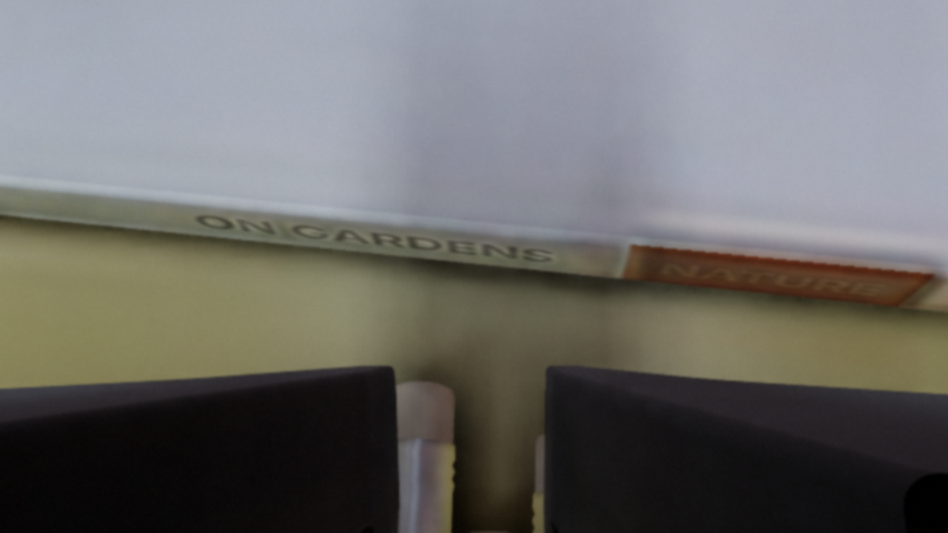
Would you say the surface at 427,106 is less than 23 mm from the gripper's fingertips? No.
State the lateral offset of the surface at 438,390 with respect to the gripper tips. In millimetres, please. Left 4 mm.
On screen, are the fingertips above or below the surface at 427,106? Below.
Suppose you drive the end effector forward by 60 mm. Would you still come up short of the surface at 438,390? No.
